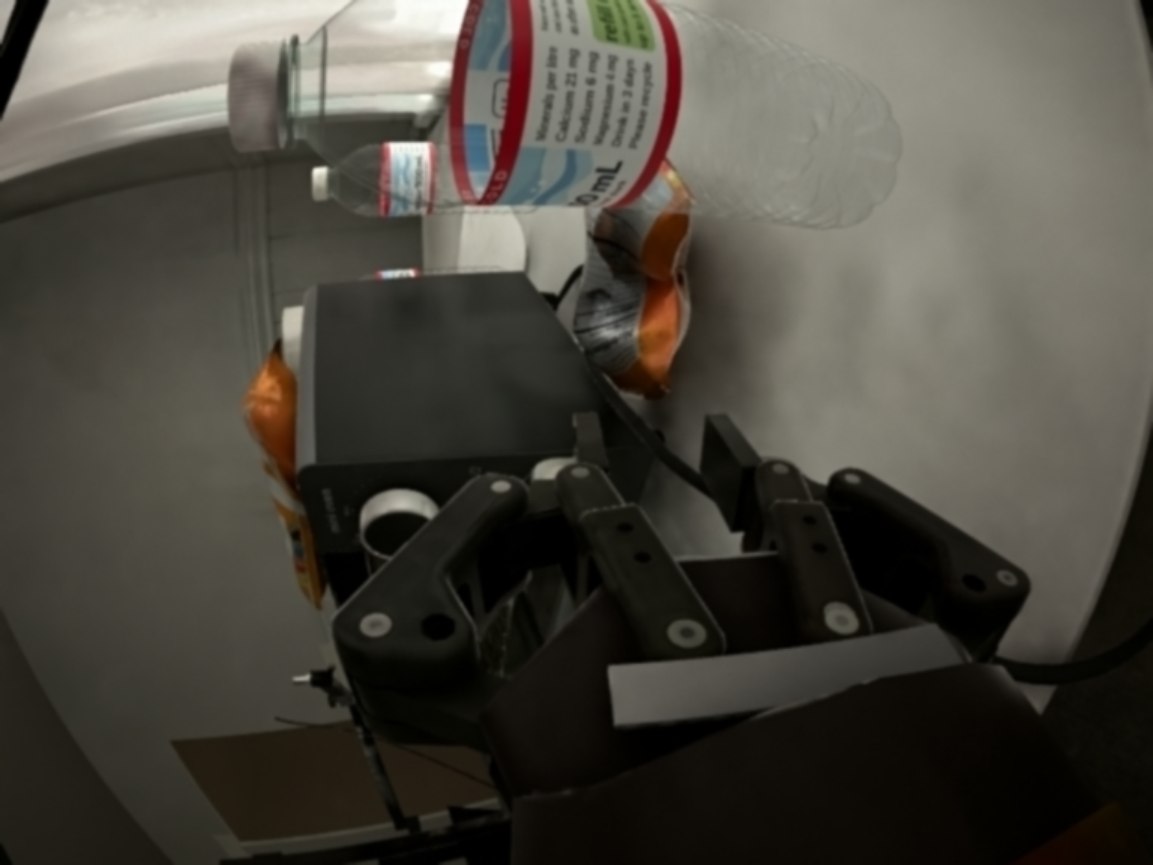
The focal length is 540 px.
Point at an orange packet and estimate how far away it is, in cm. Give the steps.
Location: (626, 307)
Opposite edges: (578, 297), (690, 309)
Apparent span = √((690 - 578)² + (309 - 297)²) = 113 px
Real span ≈ 5.5 cm
Distance = focal length × real span / apparent span = 540 × 5.5 / 113 = 26.3 cm
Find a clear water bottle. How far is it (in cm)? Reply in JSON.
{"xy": [523, 140], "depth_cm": 9.9}
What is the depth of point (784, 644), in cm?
7.7
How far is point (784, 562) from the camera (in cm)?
9.1
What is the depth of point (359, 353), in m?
0.306
